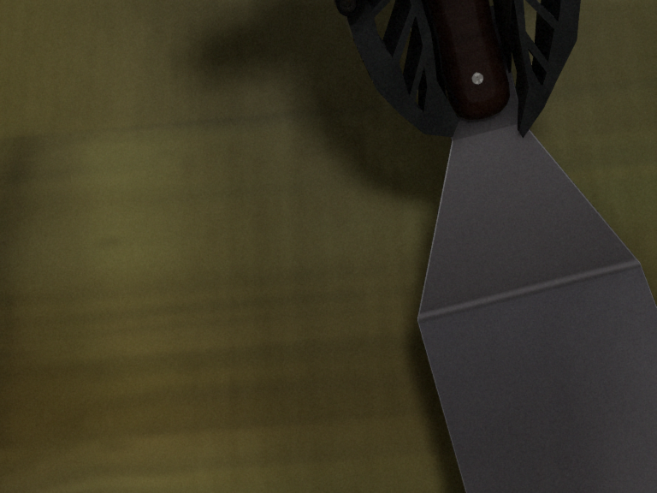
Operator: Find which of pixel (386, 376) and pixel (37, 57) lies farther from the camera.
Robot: Pixel (37, 57)
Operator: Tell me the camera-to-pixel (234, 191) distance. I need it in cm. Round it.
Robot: 55 cm
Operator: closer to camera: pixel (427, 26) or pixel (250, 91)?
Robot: Pixel (427, 26)
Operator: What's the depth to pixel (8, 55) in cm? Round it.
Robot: 59 cm
